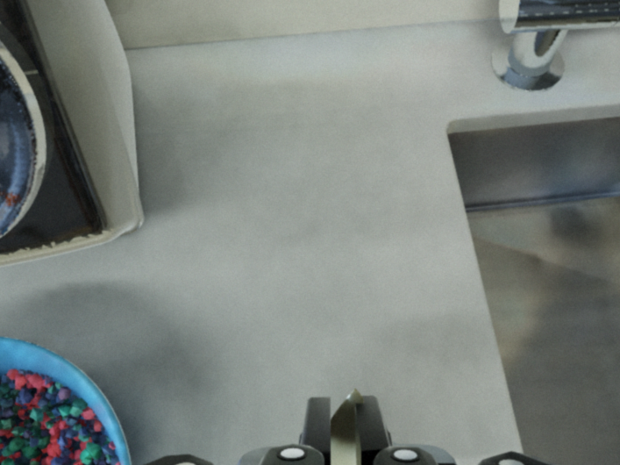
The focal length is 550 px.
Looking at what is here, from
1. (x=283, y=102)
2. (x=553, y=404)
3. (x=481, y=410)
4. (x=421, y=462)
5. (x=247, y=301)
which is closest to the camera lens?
(x=421, y=462)

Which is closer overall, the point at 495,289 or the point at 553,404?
the point at 553,404

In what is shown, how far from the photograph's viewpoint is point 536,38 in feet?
1.27

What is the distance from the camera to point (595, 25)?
37.2 centimetres

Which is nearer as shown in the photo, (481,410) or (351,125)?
(481,410)

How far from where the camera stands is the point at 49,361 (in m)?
0.29

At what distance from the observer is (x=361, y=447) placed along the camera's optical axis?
11.0cm

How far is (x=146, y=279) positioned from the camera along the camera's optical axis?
14.47 inches

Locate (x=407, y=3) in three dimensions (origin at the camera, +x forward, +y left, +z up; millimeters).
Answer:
(431, -77, 181)

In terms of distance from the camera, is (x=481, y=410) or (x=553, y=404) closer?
(x=481, y=410)

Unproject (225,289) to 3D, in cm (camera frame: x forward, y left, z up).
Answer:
(36.2, 5.5, -3.7)

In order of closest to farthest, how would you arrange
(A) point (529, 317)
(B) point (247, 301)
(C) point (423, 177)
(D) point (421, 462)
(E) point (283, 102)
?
(D) point (421, 462)
(B) point (247, 301)
(C) point (423, 177)
(E) point (283, 102)
(A) point (529, 317)

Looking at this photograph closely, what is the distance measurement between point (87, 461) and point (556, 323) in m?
0.41

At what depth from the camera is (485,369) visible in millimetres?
333

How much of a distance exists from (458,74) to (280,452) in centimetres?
38.8

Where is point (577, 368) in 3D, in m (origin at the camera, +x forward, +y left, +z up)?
(0.490, -0.245, -0.124)

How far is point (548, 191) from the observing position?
544mm

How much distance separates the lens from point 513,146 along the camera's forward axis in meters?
0.46

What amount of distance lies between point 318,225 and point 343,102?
0.11m

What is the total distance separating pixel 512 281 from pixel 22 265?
1.369 feet

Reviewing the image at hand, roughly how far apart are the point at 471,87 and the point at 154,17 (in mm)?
249

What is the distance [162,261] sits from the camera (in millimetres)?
373

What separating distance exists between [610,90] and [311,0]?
0.24 m
